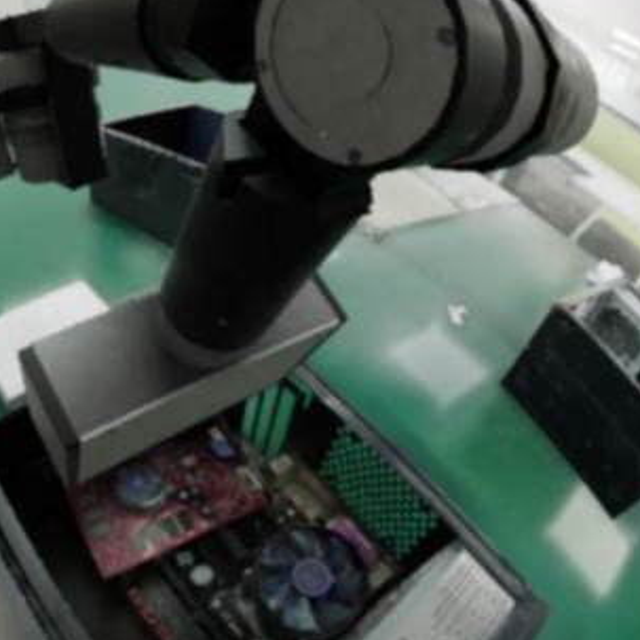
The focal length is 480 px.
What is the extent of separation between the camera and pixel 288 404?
56.8 centimetres

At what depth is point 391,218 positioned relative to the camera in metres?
1.06

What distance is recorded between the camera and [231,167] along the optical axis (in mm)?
111

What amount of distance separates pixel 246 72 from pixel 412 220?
94.5 centimetres

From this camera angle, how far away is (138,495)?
1.191ft

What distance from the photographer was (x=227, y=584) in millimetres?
349

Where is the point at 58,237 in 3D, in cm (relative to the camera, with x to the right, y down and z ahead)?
(-44.0, -16.6, 74.0)

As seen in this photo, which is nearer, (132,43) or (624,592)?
(132,43)

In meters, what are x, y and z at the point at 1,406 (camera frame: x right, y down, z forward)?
(-0.369, 0.084, 0.460)

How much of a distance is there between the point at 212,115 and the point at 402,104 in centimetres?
93.9

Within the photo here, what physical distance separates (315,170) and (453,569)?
28.2cm

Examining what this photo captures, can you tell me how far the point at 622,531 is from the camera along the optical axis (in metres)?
0.56

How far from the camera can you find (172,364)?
17.5 cm

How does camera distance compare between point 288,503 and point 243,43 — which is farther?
point 288,503

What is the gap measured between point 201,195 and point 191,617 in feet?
1.16

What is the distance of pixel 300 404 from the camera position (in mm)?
400
